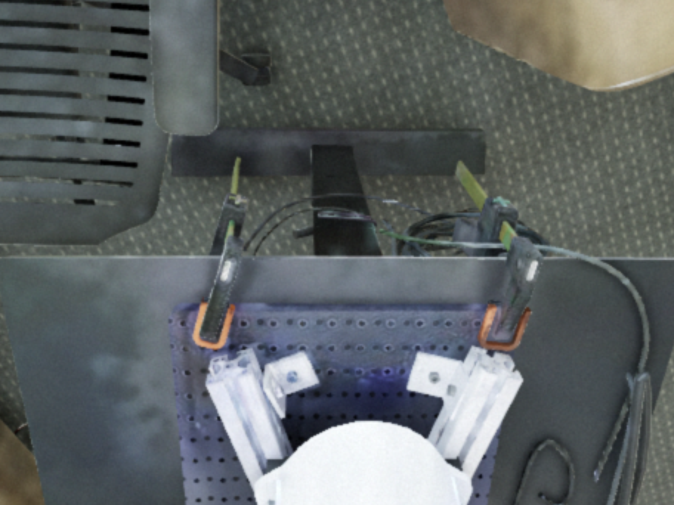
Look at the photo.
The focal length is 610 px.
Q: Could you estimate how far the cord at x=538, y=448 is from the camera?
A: Roughly 24.2 in
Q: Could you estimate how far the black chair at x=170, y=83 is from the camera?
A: Roughly 18.8 in
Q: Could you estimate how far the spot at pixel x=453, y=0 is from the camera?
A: Roughly 37.5 in
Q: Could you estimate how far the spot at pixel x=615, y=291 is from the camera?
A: Roughly 21.7 in
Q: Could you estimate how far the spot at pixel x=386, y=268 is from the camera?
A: Roughly 20.8 in
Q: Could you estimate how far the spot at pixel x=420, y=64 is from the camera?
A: Roughly 45.9 in
